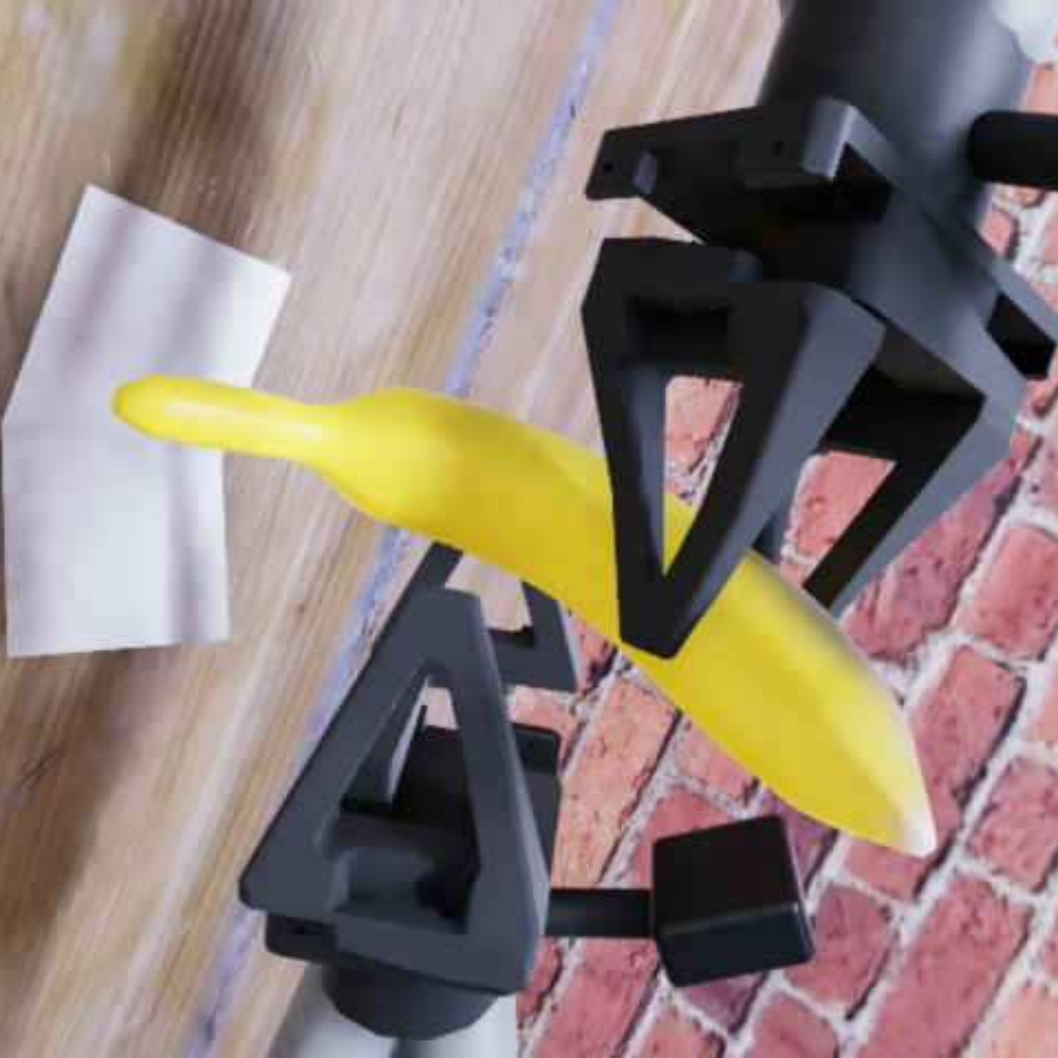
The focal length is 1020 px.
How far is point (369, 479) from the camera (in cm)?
22.9
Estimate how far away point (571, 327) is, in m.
0.65
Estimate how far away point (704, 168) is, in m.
0.20
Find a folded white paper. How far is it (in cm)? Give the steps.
Location: (133, 574)
Endpoints: (94, 650), (169, 220)
Apparent span = √((169 − 94)² + (650 − 220)²) = 436 px
Physical span ≈ 14.8 cm
Distance = focal length × physical span ÷ apparent span = 1020 × 14.8 ÷ 436 = 34.6 cm
